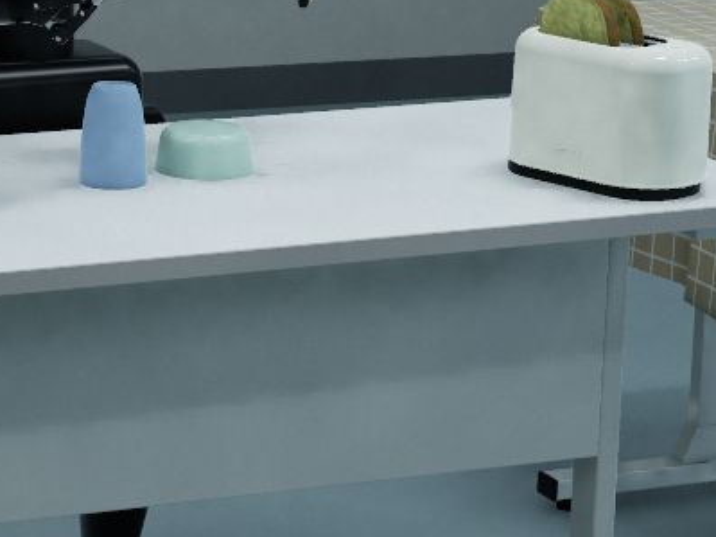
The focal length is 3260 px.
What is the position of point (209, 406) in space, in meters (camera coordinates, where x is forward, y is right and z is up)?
(3.640, -0.166, -0.154)

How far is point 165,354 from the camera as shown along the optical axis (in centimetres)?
360.1

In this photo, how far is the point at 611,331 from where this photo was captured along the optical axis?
3.853 m

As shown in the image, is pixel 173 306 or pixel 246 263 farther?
pixel 173 306

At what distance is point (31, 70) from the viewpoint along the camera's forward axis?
391.1 centimetres

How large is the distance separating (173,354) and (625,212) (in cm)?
52.2

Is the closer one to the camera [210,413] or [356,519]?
[210,413]

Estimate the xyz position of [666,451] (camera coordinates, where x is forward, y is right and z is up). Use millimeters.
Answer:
(5194, 490, -291)

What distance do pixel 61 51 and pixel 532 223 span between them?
750mm

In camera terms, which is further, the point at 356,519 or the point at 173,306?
the point at 356,519

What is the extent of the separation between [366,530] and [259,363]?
45.67 inches

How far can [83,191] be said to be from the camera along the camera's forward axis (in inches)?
139.62

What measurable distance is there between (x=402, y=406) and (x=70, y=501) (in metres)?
0.410

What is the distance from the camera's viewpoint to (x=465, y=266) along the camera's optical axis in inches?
147.09

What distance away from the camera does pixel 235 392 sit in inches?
143.70

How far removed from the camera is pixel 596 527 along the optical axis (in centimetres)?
391.2

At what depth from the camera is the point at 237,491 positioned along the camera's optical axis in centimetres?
368.2
